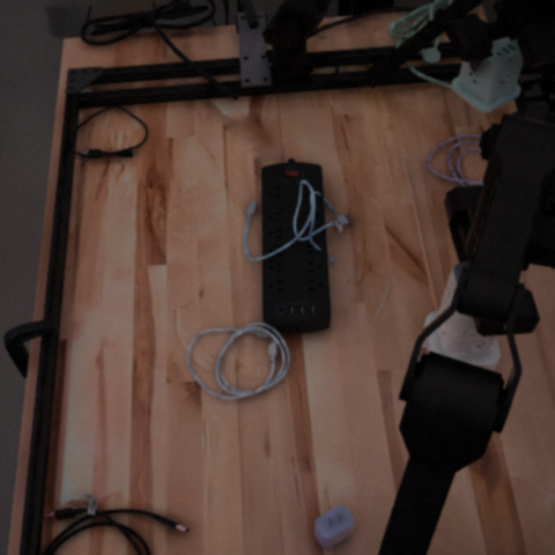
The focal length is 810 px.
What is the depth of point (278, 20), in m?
1.25
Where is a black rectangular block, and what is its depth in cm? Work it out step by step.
Pixel: (291, 285)
Endpoints: (262, 284), (329, 280)
Apparent size = √((329 − 262)² + (284 − 280)²) = 67 px
True size ≈ 9.2 cm
Depth = focal length × true size ÷ apparent size = 810 × 9.2 ÷ 67 = 111.2 cm
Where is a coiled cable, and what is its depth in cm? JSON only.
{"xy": [265, 332], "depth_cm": 110.1}
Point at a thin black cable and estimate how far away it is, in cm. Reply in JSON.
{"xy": [89, 153], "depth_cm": 130.4}
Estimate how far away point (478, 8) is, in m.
1.45
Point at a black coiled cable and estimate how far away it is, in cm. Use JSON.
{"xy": [61, 512], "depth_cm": 97.0}
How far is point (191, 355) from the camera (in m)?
1.10
